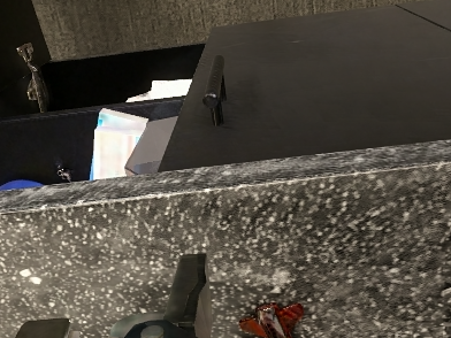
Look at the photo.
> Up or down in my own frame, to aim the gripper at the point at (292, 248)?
down
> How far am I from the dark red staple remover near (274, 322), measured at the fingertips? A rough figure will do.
19 centimeters
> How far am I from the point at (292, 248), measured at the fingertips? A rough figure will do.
17 centimeters
